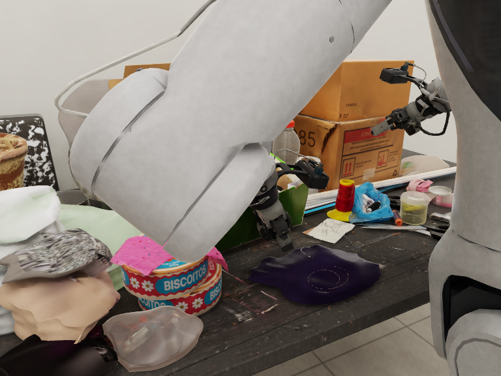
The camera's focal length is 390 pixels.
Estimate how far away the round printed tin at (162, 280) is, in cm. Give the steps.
True size ~ 12.3 cm
Endpoints: (124, 285), (208, 275)
Size in pixels = sqrt((208 - 124)**2 + (285 - 275)**2) = 85 px
Depth = focal length * true size / size in pixels = 390 * 12.3 / 85 = 56.4 cm
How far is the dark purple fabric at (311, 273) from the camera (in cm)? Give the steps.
True size ~ 19.6 cm
Endpoints: (260, 261), (367, 288)
Size in pixels = sqrt((367 - 260)**2 + (288 - 261)**2) = 110 px
Depth = focal length * true size / size in pixels = 390 * 19.6 / 110 = 69.5 cm
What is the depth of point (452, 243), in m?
0.467
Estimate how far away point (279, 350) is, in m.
0.526
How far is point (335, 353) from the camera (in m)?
1.518
